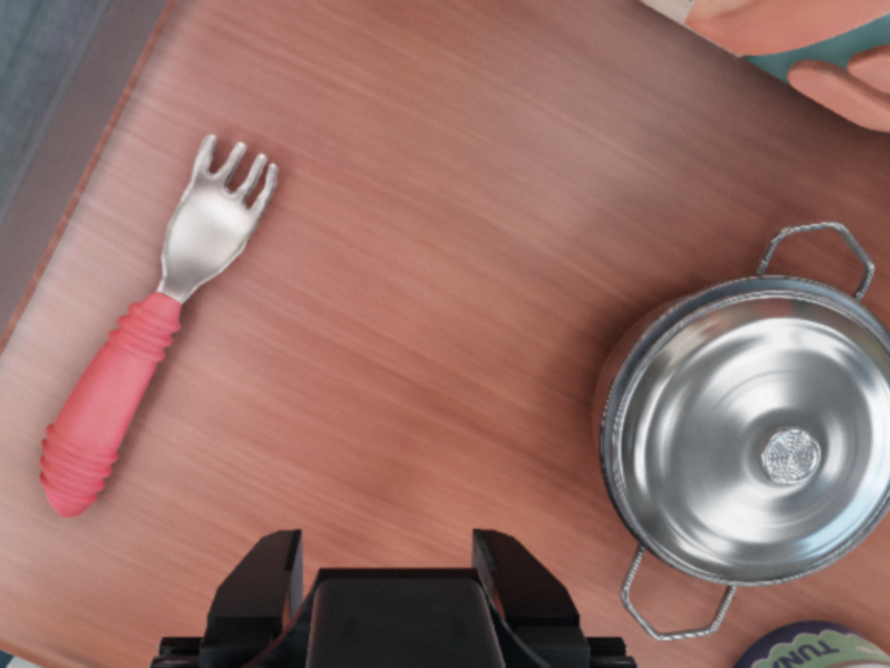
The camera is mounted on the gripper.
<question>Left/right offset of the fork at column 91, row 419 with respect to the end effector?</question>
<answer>Approximately 9.4 cm left.</answer>
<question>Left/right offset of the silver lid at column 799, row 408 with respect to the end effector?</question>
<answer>Approximately 12.1 cm right.</answer>
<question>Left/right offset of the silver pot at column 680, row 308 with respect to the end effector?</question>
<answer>Approximately 8.8 cm right.</answer>
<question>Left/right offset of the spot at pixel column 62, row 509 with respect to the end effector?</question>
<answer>Approximately 10.7 cm left.</answer>
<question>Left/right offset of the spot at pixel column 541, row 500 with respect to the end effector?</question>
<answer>Approximately 5.7 cm right.</answer>
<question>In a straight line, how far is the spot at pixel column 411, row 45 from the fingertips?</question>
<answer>16.2 cm, roughly.</answer>
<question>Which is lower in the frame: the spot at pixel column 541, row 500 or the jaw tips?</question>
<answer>In the frame, the jaw tips appear lower than the spot at pixel column 541, row 500.</answer>
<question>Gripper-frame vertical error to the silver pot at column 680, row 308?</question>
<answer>It's 6.5 cm up.</answer>
